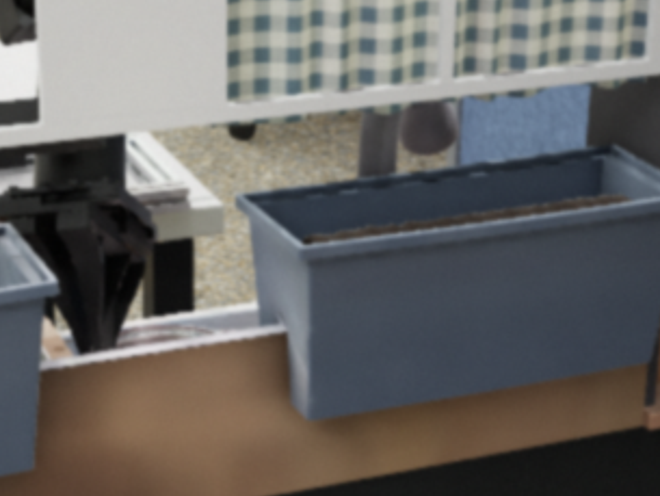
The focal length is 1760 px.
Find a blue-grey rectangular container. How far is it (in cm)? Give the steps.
Position in the image: (462, 321)
Endpoints: (463, 164), (493, 389)
Apparent size = √((493 - 463)² + (389 - 164)²) = 227 px
Actual size ≈ 14.2 cm
Distance from the camera = focal length · actual size / apparent size = 1760 · 14.2 / 227 = 110.1 cm
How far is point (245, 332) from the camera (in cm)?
101.7
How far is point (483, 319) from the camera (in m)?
1.027
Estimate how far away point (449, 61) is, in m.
1.004
